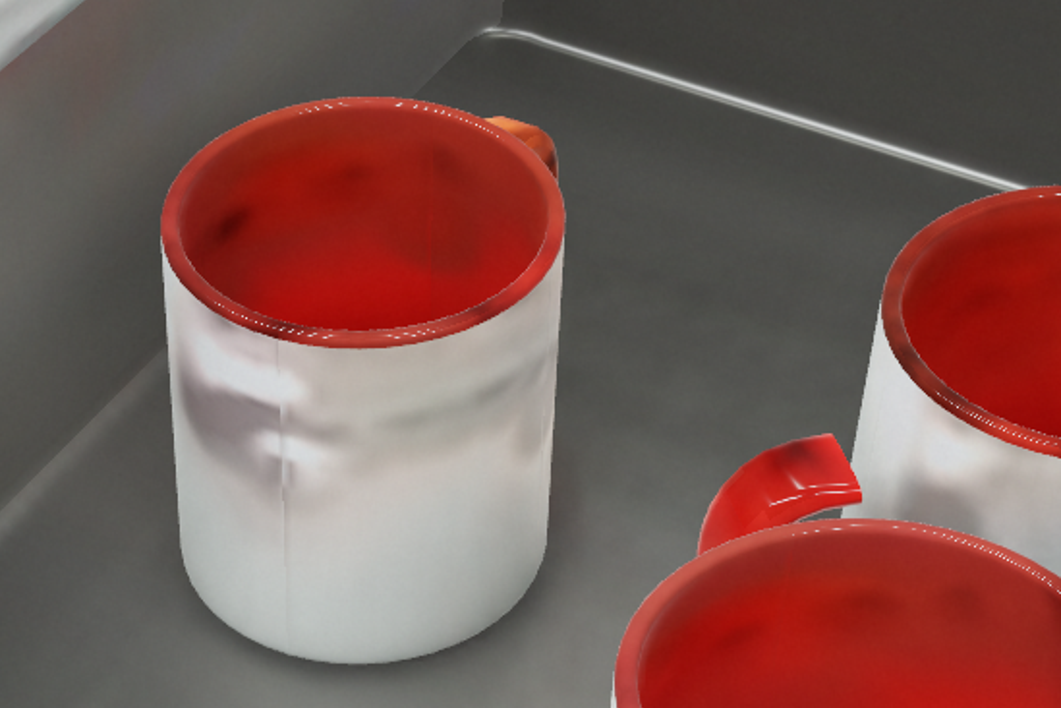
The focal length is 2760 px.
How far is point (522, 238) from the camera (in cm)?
60.4
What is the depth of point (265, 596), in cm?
60.2
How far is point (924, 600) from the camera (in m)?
0.51
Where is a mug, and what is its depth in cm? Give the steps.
Location: (441, 265)
Edges: (363, 96), (363, 663)
Size in pixels = 663 - 96 = 567 px
True size ≈ 12.4 cm
Distance from the camera = focal length × true size / size in pixels = 2760 × 12.4 / 567 = 60.4 cm
